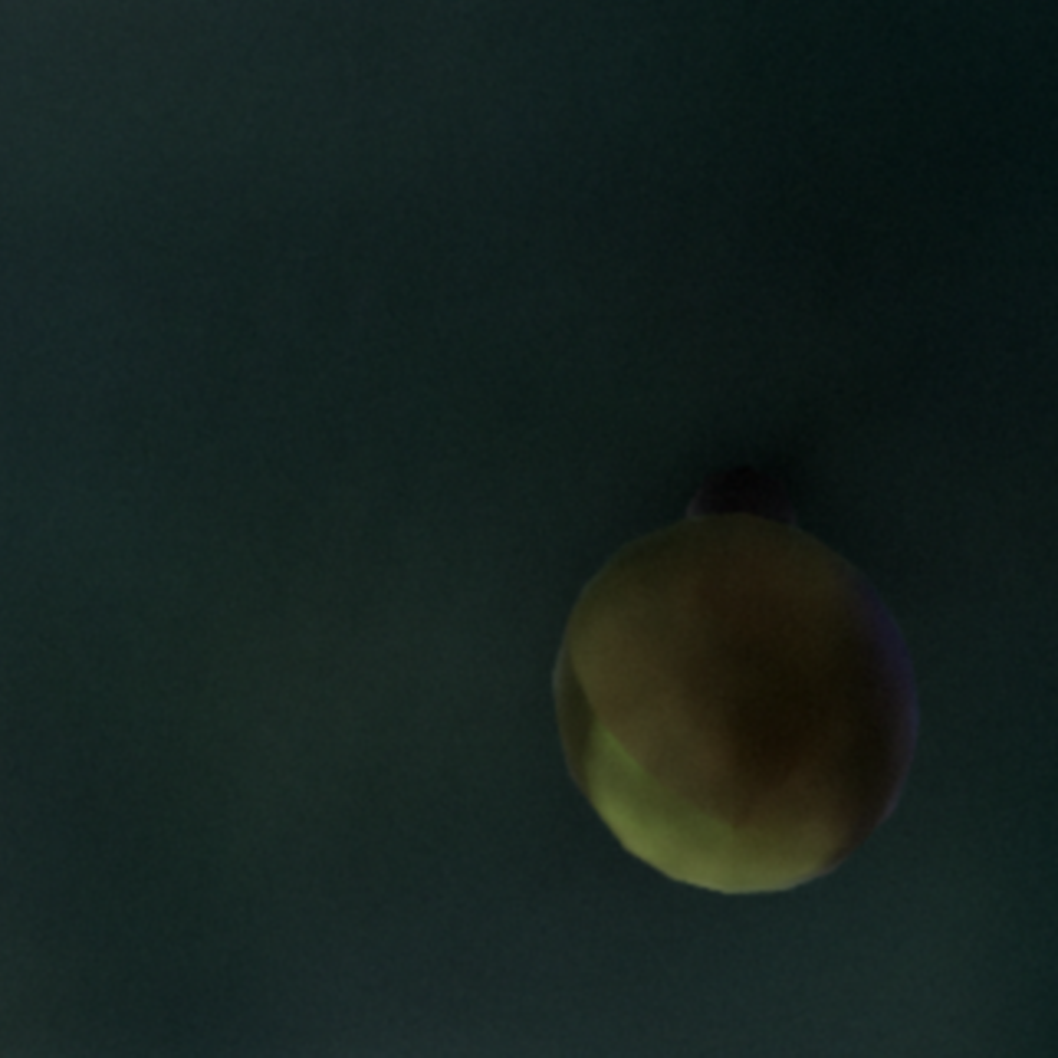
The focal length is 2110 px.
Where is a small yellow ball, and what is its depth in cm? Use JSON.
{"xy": [763, 642], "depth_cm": 11.2}
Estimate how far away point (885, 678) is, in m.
0.12
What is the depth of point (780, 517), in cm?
13.6
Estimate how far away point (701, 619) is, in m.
0.11
